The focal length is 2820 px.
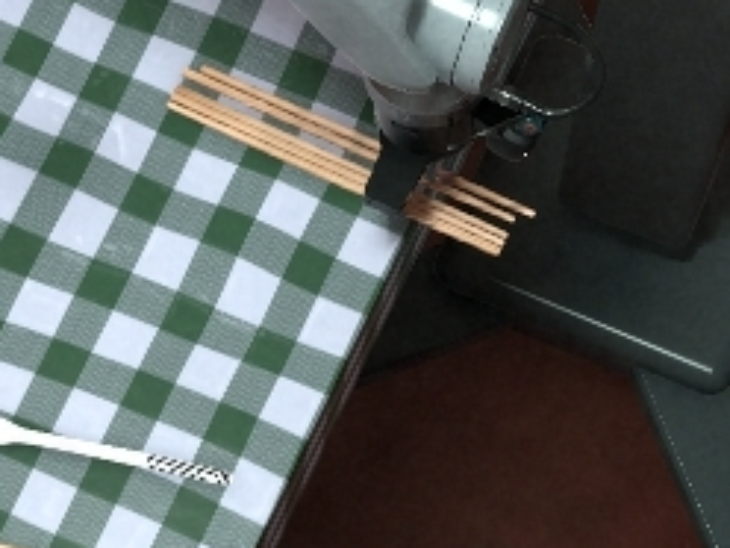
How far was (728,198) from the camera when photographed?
248.6 centimetres

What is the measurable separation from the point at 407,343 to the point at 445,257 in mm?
82

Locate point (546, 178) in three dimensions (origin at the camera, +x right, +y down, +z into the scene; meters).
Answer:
(0.159, -0.084, 2.489)

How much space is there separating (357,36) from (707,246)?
0.974m

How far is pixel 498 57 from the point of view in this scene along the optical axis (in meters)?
1.592

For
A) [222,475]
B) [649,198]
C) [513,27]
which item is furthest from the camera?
[649,198]

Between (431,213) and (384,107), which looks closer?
(384,107)

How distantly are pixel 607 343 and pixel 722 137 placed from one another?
32.8cm

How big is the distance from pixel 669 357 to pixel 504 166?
225 mm

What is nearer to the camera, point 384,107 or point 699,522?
point 384,107

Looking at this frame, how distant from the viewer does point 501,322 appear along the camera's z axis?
8.119 ft

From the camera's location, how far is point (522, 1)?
1590mm

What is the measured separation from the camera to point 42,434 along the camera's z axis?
5.859 feet

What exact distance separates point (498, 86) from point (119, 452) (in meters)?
0.341

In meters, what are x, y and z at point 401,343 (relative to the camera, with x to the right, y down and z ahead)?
(0.032, 0.060, 2.463)

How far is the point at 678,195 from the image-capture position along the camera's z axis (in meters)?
2.295

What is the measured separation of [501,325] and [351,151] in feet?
2.123

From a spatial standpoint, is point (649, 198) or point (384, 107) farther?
point (649, 198)

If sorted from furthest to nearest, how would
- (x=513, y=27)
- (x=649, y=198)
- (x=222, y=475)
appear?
(x=649, y=198) > (x=222, y=475) > (x=513, y=27)

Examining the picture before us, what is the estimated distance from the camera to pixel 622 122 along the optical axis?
2.211m

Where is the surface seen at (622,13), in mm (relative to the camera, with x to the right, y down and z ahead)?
(186, -188, 2041)

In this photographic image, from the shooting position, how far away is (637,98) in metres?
2.161

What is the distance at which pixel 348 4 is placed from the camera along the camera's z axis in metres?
1.515
